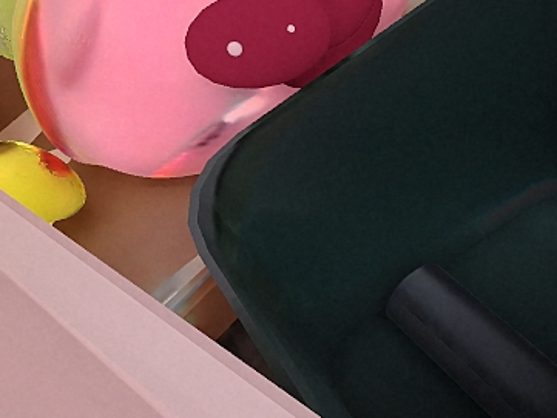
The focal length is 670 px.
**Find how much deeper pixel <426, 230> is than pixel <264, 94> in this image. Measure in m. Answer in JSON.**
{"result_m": 0.044}

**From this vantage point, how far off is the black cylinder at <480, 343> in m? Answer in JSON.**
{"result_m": 0.259}

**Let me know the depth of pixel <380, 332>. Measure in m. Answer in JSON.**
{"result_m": 0.304}

